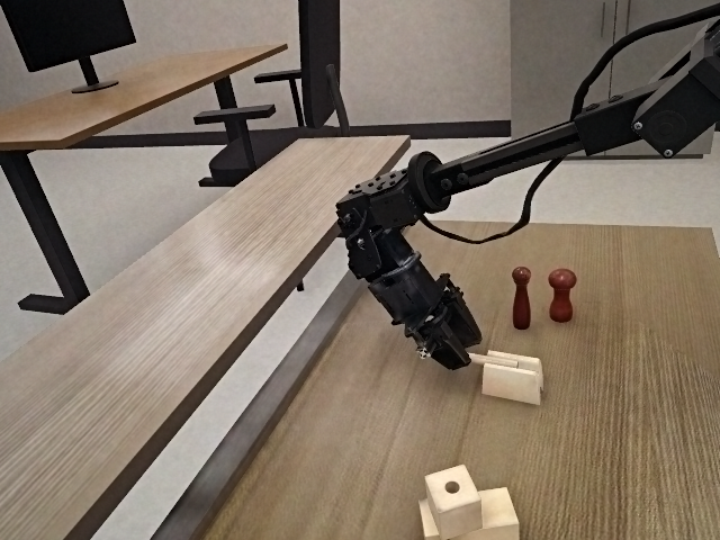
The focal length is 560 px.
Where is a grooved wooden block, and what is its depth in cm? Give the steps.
Location: (525, 383)
Edge pixels: (483, 372), (543, 382)
Apparent size = √((543 - 483)² + (382 - 372)²) = 61 px
Actual size ≈ 5.4 cm
Depth = focal length × actual size / apparent size = 560 × 5.4 / 61 = 49.6 cm
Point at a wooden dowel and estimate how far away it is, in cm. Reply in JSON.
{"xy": [474, 358], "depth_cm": 51.6}
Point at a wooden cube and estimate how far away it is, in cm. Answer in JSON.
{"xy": [460, 506], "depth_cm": 35.6}
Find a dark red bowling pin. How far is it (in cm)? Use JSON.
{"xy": [523, 309], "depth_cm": 58.1}
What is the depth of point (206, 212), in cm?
65.5
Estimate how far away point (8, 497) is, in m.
0.318
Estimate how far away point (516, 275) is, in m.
0.563
